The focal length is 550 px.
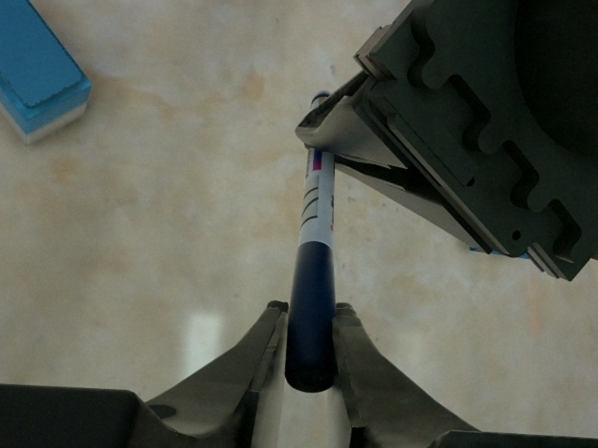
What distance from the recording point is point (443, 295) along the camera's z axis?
0.349m

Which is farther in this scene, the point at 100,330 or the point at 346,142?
the point at 100,330

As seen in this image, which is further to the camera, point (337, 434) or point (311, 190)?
point (311, 190)

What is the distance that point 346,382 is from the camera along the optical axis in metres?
0.092

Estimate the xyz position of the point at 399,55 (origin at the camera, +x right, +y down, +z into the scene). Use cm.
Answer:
(2.0, -3.4, 11.1)

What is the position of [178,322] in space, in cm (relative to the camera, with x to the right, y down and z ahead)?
(-6.0, 4.9, 27.0)

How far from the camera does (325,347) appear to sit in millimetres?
121

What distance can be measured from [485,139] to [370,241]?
0.216m

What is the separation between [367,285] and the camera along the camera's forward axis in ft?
1.064

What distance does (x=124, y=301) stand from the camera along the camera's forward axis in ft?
0.854

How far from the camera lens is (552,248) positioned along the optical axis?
0.449 feet

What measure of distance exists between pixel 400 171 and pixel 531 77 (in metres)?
0.052

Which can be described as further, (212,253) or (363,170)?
(212,253)

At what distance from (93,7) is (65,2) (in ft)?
0.043

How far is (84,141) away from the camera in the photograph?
264mm

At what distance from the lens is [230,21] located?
31.2 cm

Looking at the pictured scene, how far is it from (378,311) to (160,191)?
0.144 meters
